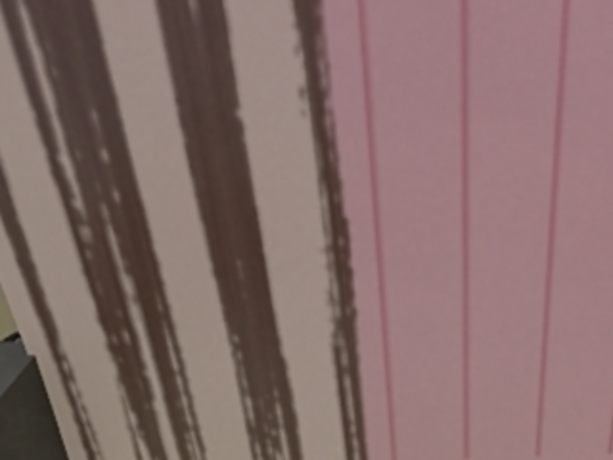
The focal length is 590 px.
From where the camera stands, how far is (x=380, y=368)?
78 millimetres

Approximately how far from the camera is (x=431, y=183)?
0.063 metres

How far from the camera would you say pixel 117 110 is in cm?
6.5

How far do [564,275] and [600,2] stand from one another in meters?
0.032

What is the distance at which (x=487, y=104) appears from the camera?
0.058 meters

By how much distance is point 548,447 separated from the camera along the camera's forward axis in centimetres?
8.1

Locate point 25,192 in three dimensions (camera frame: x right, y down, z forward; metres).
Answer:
(-0.030, -0.005, 0.072)

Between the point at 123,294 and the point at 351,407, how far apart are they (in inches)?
1.28

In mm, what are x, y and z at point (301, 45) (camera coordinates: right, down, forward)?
(0, -19, 58)

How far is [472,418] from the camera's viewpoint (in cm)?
8.0

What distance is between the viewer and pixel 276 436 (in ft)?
0.284

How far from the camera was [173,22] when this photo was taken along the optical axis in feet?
0.193

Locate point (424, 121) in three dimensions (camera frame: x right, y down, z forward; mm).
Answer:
(13, -12, 60)

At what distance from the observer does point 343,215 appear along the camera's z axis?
67mm
